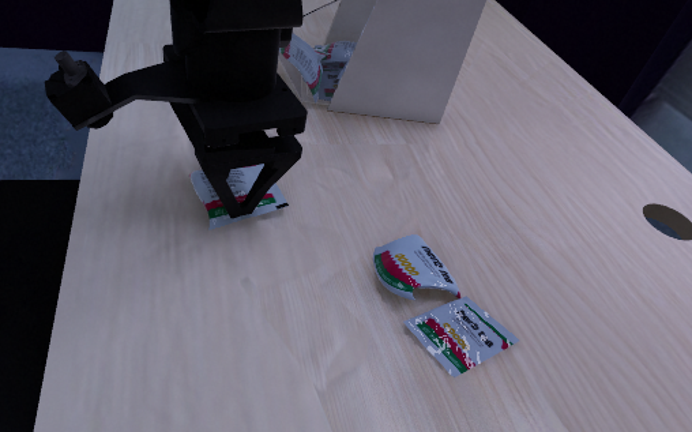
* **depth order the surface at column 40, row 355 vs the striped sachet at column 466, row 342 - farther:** surface at column 40, row 355
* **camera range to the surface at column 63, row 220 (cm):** 92.3
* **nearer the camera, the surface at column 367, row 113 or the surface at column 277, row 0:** surface at column 277, row 0
